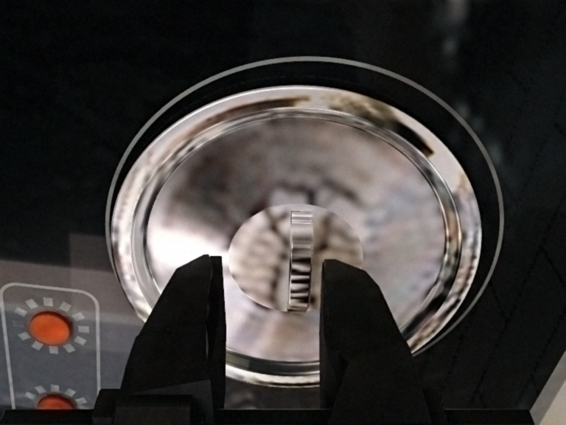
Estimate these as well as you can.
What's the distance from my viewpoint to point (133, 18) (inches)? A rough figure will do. 5
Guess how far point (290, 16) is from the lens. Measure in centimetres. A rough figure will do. 14
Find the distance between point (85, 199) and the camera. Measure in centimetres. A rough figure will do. 16
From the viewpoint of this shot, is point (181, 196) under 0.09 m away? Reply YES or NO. NO
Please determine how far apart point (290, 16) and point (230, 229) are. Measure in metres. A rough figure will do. 0.06
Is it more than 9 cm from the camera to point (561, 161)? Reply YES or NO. YES
